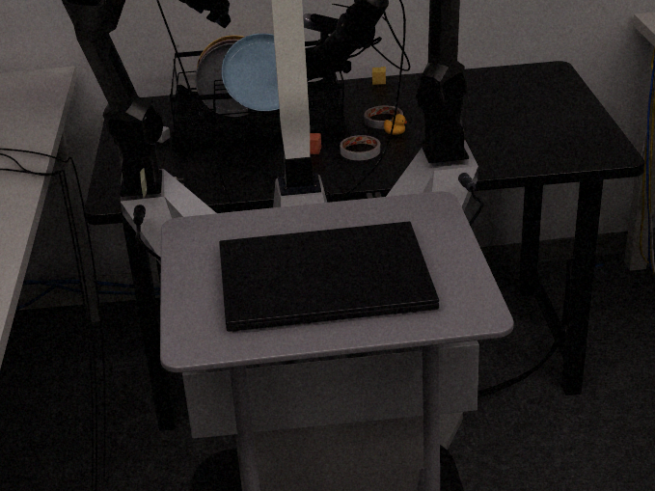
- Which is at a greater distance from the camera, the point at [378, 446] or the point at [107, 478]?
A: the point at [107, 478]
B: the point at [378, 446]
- A: the point at [107, 478]
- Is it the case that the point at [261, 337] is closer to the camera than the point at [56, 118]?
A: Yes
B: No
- A: Yes
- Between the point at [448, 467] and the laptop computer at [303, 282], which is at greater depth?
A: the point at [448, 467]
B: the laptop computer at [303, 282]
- A: the point at [448, 467]
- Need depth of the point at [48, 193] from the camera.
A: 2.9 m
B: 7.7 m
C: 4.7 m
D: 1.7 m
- A: 2.9 m
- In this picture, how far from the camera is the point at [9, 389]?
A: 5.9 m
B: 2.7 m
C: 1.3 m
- B: 2.7 m
